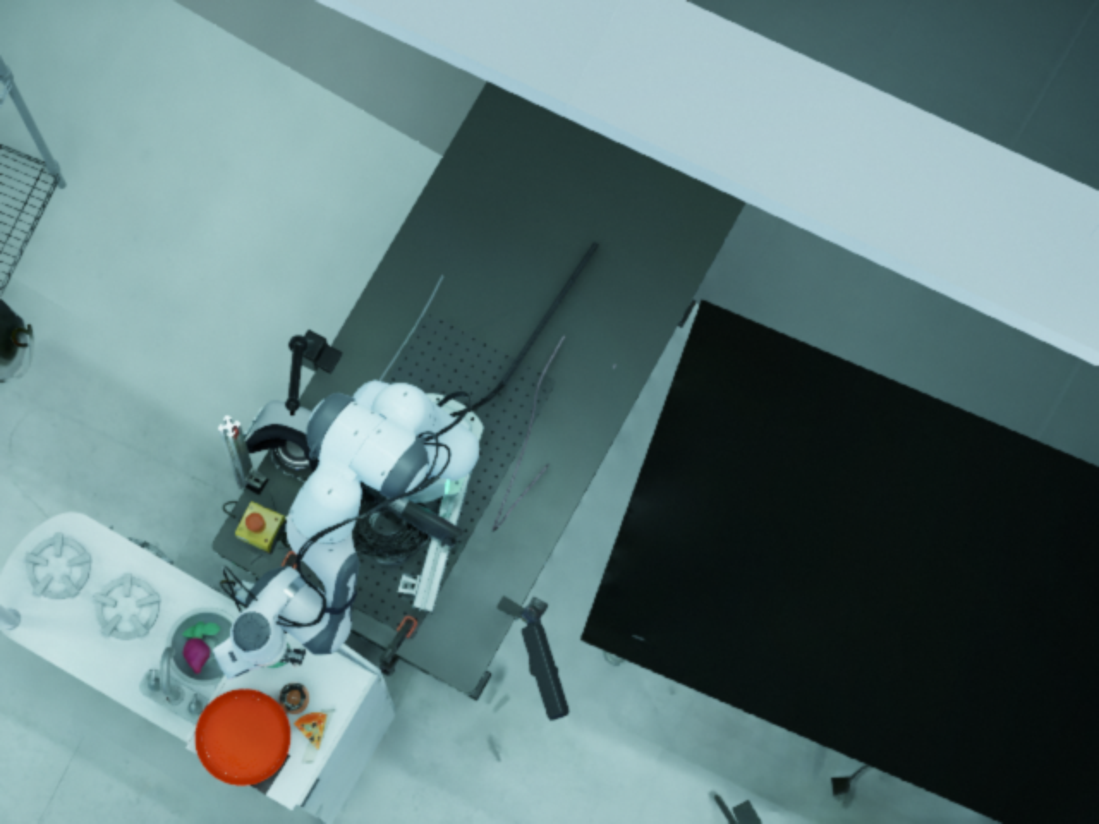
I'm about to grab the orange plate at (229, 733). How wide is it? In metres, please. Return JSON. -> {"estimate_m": 0.18}
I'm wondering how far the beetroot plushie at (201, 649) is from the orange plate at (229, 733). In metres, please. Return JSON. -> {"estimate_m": 0.42}
